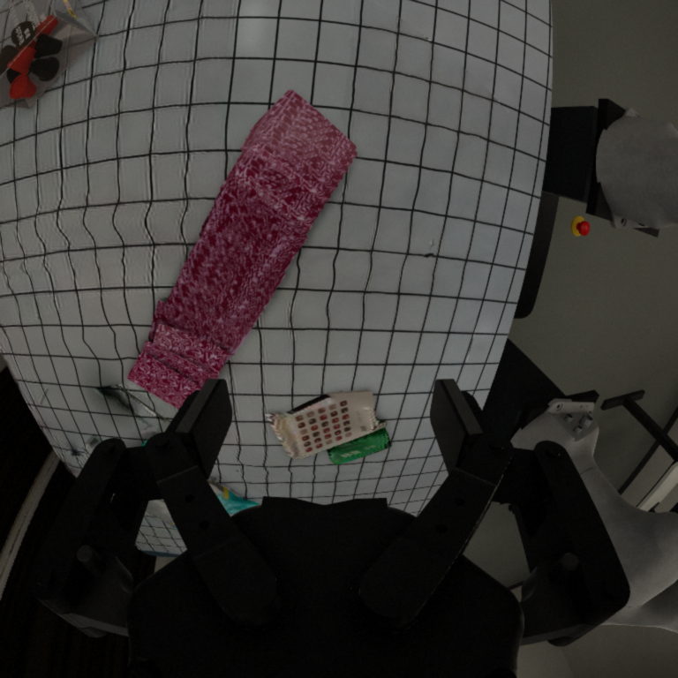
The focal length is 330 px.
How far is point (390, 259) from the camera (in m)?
0.350
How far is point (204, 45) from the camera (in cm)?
20.9
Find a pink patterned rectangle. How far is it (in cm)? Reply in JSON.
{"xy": [163, 355], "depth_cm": 35.7}
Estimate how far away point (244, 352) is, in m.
0.380
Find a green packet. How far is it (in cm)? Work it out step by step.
Position in the image: (378, 444)
Edge pixels: (329, 459), (389, 436)
Size in the image = √((389 - 329)² + (459 - 436)²) = 64 px
True size ≈ 9.8 cm
Depth = focal length · true size / size in the image = 330 · 9.8 / 64 = 50.5 cm
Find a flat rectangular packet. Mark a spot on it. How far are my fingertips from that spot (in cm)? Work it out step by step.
Where the fingertips would meet: pixel (330, 391), depth ≈ 14.0 cm
Flat rectangular packet: pixel (297, 433), depth ≈ 45.0 cm
Ahead = object depth - fingertip depth = 45.0 - 14.0 = 31.0 cm
Right of the fingertips ≈ -5.5 cm
Down from the fingertips ≈ 11.0 cm
Distance = √(ahead² + right² + down²) = √(31.0² + (-5.5)² + 11.0²) = 33.4 cm
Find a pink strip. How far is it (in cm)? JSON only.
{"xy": [305, 162], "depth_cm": 28.3}
